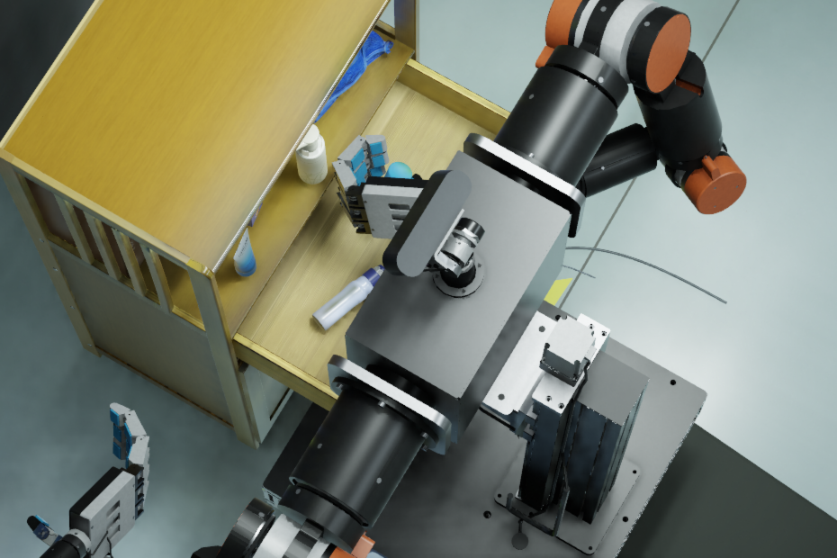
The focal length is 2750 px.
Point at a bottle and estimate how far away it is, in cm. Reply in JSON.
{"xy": [347, 302], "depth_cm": 436.9}
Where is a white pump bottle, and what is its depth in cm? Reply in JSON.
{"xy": [310, 174], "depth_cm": 427.8}
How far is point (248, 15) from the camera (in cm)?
400.6
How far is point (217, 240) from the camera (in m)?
3.91
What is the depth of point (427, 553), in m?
4.52
